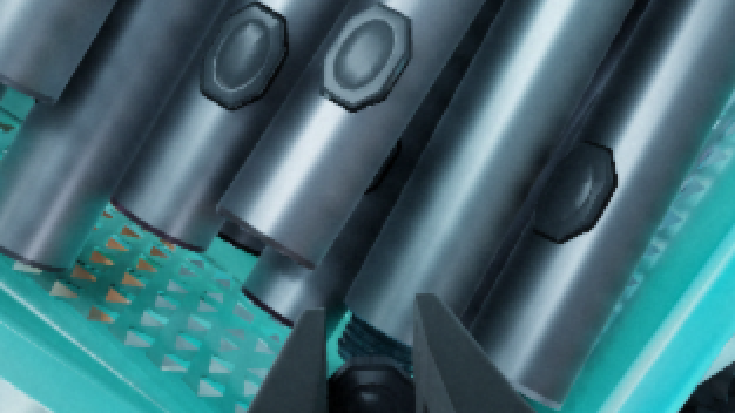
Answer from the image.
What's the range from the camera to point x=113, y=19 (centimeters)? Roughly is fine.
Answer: Approx. 17 centimeters.
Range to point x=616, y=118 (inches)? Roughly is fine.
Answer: Approx. 7 inches.
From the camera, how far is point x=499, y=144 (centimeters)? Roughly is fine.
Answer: Approx. 17 centimeters.
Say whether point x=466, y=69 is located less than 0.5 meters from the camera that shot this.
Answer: Yes.
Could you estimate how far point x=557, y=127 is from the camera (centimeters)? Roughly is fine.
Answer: Approx. 18 centimeters.
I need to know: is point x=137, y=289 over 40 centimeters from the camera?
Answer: No.
